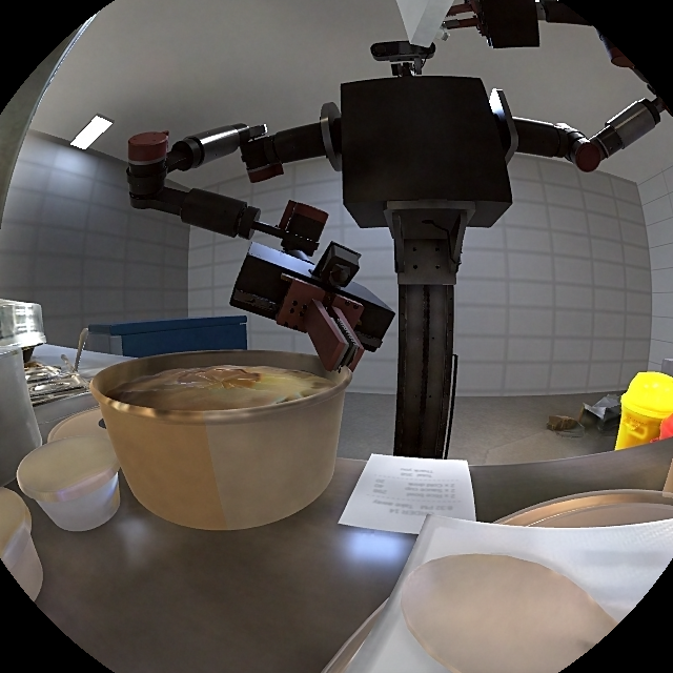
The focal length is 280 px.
Using depth, how far is the white receipt slip near (x=389, y=482) from point (x=168, y=362)?
(A) 18 cm
(B) 11 cm
-> A
Hey, which is nearer the camera, point (x=225, y=485) or the white receipt slip near (x=389, y=482)?
(A) point (x=225, y=485)
(B) the white receipt slip near (x=389, y=482)
-> A
How far apart, point to point, are point (x=286, y=463) and the paper bowl near (x=215, y=468)?
(A) 3 cm
(B) 1 cm
-> A
